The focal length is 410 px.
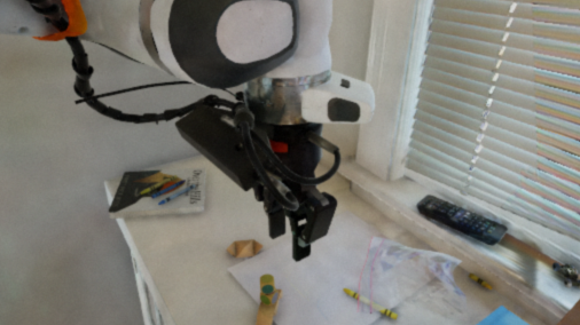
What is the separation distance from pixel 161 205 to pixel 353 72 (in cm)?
47.1

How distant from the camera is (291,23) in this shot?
12.51 inches

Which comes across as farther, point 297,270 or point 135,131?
point 135,131

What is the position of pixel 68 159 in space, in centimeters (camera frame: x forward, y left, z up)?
(86.9, 47.1, 0.6)

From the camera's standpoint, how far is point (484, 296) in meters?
0.648

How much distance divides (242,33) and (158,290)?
487 mm

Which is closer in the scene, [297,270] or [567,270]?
[567,270]

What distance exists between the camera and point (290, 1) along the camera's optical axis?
0.308 meters

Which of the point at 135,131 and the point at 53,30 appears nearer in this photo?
the point at 53,30

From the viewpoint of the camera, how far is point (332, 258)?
714mm

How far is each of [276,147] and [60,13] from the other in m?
0.211

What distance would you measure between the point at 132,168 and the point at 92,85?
0.710 feet

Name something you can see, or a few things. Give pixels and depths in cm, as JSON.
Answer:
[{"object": "block", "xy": [251, 251], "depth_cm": 71.2}, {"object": "book", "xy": [130, 196], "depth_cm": 84.3}, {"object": "clear plastic bag", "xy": [412, 271], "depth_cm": 60.1}, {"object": "remote control", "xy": [476, 229], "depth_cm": 64.7}]

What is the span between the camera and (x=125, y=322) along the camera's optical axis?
3.709 ft

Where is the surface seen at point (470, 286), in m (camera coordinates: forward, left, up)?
(0.667, -0.288, -0.198)

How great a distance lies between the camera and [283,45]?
0.319 metres

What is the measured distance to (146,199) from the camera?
2.735 feet

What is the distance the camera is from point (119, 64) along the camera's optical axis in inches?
33.38
